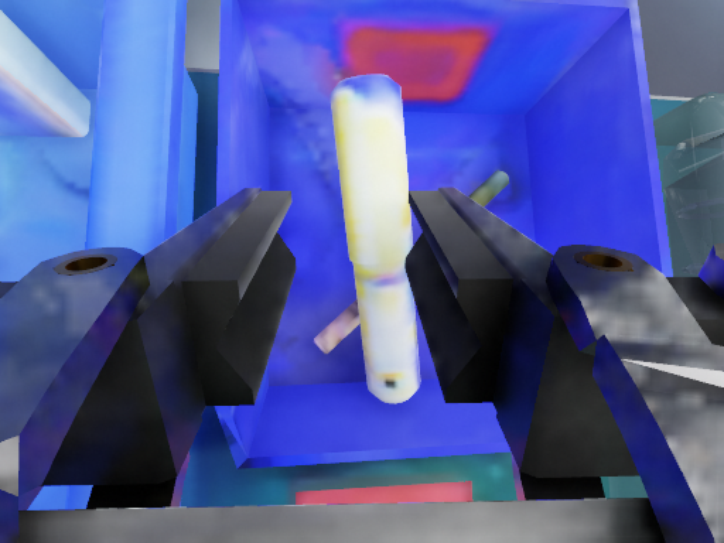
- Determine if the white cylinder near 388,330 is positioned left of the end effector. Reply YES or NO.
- NO
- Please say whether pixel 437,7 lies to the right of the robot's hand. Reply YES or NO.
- YES
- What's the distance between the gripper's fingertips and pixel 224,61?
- ~2 inches
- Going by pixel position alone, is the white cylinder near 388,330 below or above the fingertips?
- below
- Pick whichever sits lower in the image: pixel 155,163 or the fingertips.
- the fingertips
